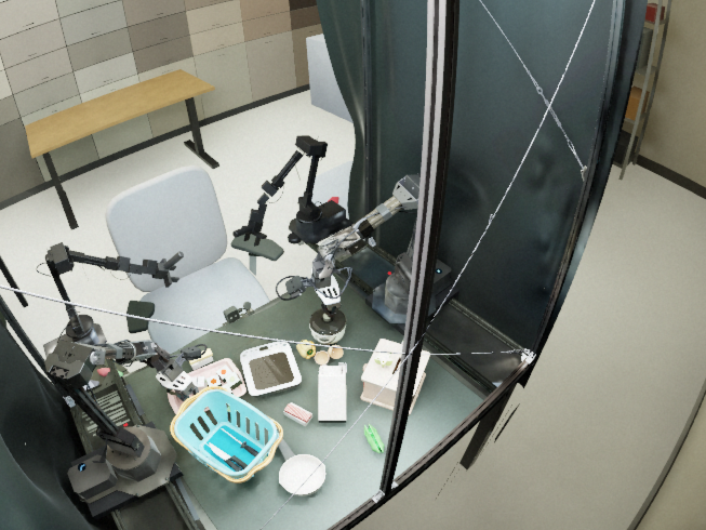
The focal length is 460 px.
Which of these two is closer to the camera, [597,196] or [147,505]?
[597,196]

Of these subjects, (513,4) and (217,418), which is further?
(217,418)

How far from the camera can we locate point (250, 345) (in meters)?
1.395

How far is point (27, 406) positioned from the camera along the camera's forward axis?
859 mm

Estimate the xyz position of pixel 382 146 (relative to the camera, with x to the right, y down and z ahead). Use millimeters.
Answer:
(97, -377, 1426)

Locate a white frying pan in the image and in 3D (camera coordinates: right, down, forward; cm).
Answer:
(297, 471), at (-12.9, 53.2, 109.0)

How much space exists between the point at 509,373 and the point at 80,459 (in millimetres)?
1245

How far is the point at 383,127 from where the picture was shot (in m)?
1.379

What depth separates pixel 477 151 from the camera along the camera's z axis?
45.25 inches

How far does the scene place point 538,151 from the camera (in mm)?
984

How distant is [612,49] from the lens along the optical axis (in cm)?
69.3

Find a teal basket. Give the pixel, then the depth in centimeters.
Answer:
(215, 401), 114.4 centimeters

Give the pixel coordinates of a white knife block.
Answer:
[335,412]

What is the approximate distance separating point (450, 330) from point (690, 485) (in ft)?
3.642

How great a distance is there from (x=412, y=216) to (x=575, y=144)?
0.679 metres

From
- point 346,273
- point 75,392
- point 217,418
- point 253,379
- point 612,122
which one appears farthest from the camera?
point 346,273

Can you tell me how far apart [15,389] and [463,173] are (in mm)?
1329

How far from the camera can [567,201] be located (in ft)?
3.266

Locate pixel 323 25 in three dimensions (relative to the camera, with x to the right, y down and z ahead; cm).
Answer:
(-8.6, -80.4, 138.8)

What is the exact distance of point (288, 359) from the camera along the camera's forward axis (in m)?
1.317
